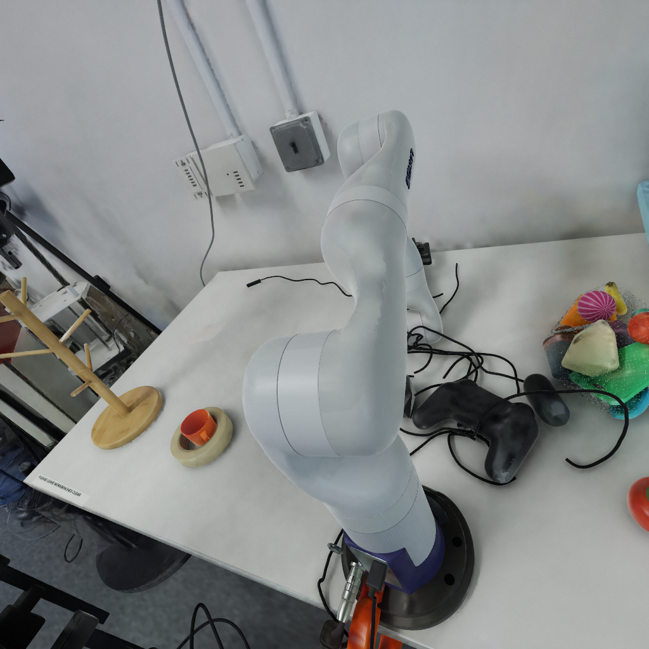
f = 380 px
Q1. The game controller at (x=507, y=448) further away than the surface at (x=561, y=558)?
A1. yes

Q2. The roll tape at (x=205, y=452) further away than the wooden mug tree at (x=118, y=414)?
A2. no

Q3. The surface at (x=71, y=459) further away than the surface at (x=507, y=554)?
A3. yes

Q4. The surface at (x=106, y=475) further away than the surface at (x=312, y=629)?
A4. no

